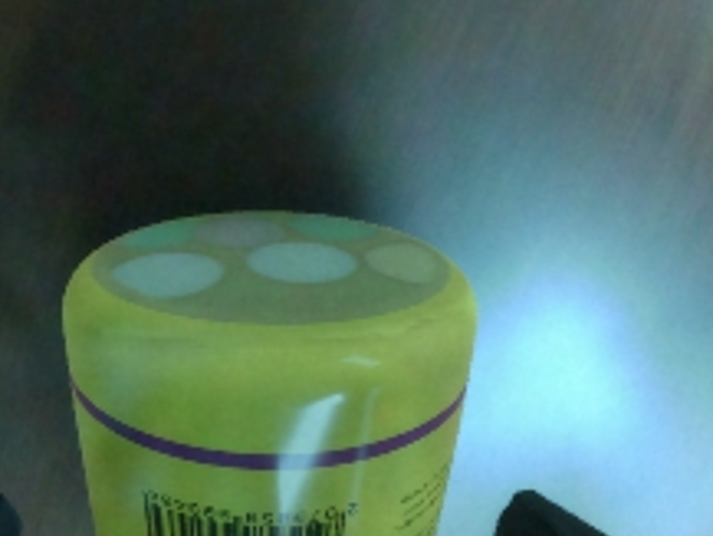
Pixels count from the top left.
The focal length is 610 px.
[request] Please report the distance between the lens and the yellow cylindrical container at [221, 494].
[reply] Its depth is about 0.061 m.
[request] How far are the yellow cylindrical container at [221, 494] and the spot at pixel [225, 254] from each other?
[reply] About 0.032 m, straight-line.
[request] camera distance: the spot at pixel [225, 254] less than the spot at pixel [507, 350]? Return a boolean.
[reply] true
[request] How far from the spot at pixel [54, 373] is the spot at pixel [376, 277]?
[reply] roughly 0.079 m
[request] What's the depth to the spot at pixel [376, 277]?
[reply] Estimated at 0.075 m.
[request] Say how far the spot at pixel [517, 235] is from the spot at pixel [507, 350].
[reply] That's roughly 0.025 m.
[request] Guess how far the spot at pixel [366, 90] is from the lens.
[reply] The camera is 0.106 m from the spot at pixel [366, 90].
